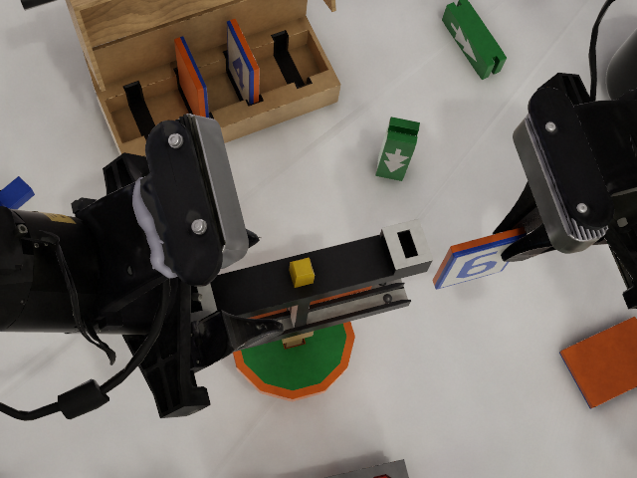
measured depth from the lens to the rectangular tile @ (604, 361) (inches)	29.1
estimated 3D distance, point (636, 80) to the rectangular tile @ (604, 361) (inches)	9.4
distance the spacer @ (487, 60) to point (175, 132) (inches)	17.4
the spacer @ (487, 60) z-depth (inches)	31.9
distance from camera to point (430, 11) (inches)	33.5
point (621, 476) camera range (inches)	28.2
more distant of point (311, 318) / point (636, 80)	point (636, 80)
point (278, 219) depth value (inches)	30.3
